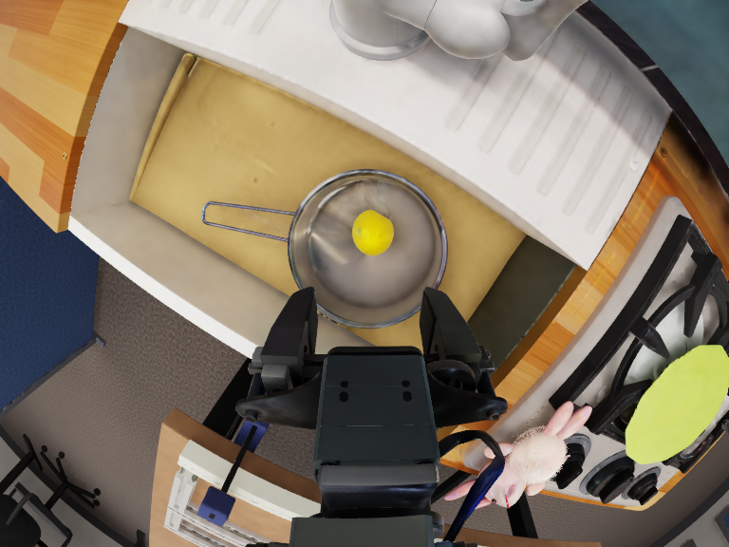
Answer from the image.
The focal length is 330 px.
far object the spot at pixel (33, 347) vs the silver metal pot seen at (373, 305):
the spot at pixel (33, 347)
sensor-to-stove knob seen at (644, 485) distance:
18.1 centimeters
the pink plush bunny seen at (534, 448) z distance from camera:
14.6 centimeters
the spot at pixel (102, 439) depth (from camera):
111.6 centimeters
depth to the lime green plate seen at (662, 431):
13.8 centimeters
